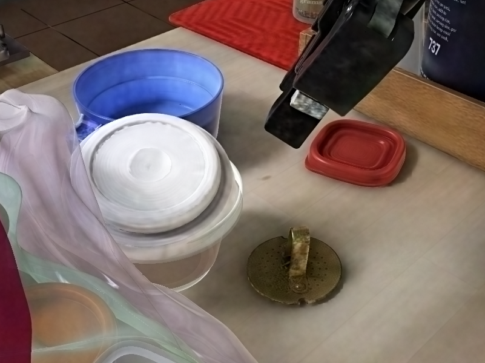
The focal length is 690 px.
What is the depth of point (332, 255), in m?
0.43
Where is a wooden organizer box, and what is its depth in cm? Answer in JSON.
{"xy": [458, 118], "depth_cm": 51.1}
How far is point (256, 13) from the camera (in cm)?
72.9
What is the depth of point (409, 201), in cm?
48.5
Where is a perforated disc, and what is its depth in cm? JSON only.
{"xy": [303, 255], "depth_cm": 40.9}
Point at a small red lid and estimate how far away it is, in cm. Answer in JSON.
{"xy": [352, 146], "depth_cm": 52.8}
